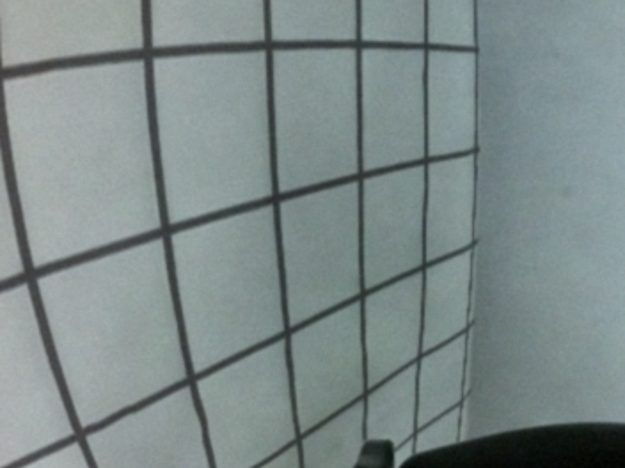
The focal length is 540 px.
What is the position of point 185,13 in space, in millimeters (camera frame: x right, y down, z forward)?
(-34, -58, 132)

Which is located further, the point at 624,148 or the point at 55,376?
the point at 624,148

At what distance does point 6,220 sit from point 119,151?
0.03 meters

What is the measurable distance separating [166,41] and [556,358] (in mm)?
227

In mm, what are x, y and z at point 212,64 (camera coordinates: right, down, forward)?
(-28, -47, 141)

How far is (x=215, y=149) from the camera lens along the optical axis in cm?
14.8

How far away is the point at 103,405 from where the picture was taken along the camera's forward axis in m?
0.14

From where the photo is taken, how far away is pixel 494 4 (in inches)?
8.45

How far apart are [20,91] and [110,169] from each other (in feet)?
0.10

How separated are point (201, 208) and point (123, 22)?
0.06 m

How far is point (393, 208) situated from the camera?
0.21m

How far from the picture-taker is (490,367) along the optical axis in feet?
0.91

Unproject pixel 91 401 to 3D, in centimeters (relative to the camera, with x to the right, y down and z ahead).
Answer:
(-6.2, 4.5, 13.4)

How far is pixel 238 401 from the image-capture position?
0.17 metres

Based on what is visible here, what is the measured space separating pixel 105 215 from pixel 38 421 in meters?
0.06

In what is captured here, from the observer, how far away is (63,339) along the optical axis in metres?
0.13

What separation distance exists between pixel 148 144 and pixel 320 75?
63mm

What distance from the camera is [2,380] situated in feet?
0.38

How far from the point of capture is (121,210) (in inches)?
5.18
